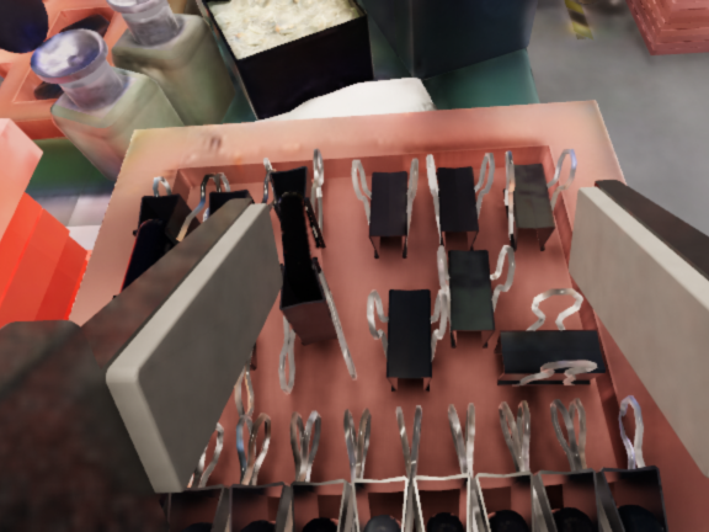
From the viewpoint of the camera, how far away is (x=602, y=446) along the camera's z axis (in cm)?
14.8

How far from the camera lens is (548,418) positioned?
155 mm

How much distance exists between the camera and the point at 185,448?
0.179ft

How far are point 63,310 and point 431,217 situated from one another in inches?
7.56

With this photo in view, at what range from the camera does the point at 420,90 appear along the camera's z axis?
351 millimetres

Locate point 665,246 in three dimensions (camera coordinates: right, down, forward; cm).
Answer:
(4.1, -0.3, 5.7)

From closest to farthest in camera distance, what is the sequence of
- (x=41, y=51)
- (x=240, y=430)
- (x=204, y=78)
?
(x=240, y=430) < (x=41, y=51) < (x=204, y=78)

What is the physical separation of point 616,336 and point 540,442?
9.9cm

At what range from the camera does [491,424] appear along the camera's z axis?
15.6cm

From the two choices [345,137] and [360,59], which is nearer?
[345,137]

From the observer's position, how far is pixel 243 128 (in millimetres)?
228

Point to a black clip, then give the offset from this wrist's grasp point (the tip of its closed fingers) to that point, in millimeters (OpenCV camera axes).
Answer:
(310, 191), offset (-30, -24, 97)

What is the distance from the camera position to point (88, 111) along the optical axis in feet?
0.976

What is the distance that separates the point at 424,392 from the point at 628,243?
0.377 ft

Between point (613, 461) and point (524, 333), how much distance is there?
5.0 cm

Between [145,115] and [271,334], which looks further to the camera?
[145,115]

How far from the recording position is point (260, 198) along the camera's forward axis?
221mm

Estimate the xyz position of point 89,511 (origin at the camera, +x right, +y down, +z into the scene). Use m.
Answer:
(-0.023, 0.022, 0.044)
